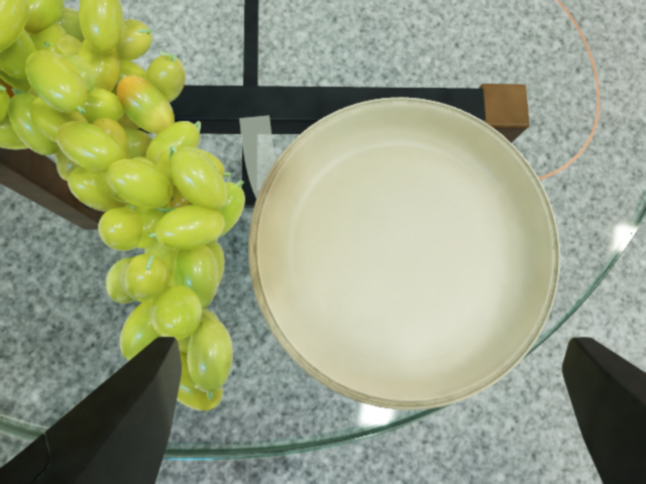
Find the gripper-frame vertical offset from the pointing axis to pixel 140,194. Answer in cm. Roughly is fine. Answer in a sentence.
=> Shift 2 centimetres down.
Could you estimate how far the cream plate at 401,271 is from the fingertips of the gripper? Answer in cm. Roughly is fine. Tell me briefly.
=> About 24 centimetres from the cream plate at 401,271.
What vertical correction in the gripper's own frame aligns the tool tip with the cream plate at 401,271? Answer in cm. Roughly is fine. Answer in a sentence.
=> The gripper should go 11 centimetres down.
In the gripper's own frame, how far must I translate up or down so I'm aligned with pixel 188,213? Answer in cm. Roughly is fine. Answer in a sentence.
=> It's 3 centimetres down.
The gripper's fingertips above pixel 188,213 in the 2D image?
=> No.
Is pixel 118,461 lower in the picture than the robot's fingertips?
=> Yes.
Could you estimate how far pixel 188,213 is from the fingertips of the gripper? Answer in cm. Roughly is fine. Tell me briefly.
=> About 15 centimetres from pixel 188,213.
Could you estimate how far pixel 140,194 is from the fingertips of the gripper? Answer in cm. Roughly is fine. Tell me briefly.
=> About 17 centimetres from pixel 140,194.
